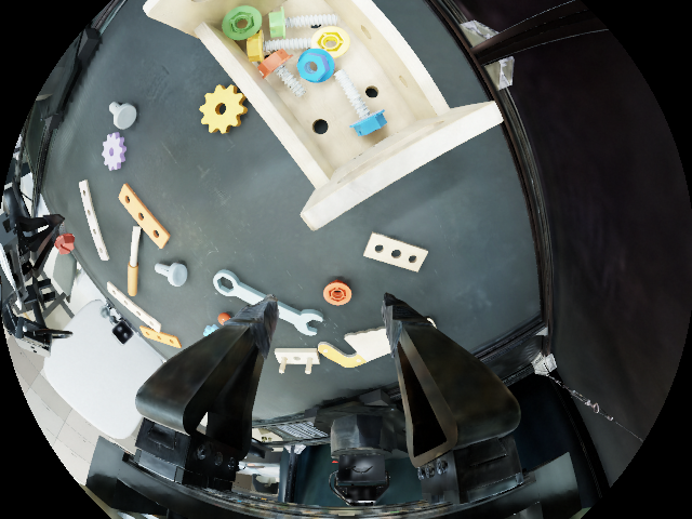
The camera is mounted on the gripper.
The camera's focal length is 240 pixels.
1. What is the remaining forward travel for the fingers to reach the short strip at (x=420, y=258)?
13.8cm
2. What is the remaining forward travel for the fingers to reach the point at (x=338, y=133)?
15.1cm
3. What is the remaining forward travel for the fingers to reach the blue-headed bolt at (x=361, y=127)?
12.4cm
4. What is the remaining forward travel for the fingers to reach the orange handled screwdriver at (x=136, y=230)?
14.3cm
